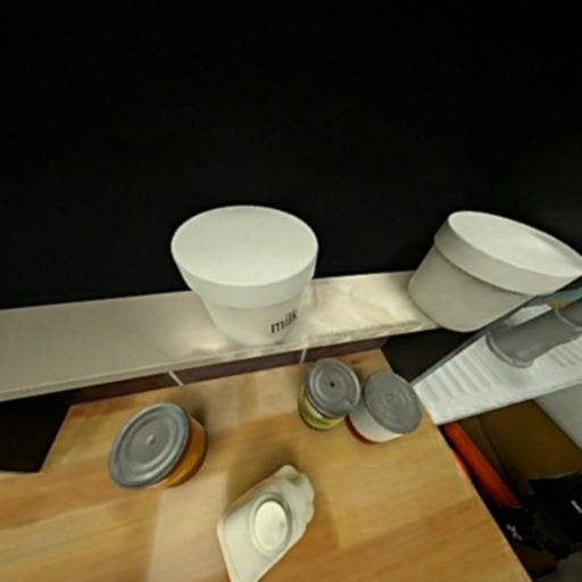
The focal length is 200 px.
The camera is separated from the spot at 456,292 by 9.7 cm.
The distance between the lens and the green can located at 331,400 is 14.7 cm.
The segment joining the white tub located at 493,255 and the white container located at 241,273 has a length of 10.0 cm.
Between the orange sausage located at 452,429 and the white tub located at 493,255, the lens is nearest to the white tub.
